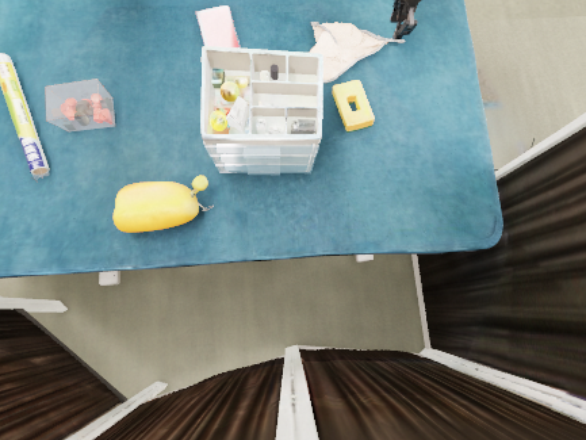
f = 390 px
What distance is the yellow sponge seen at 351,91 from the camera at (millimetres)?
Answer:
919 millimetres or so.
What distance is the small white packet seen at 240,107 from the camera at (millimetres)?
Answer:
702 millimetres or so.
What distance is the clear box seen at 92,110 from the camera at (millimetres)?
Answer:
847 millimetres or so.
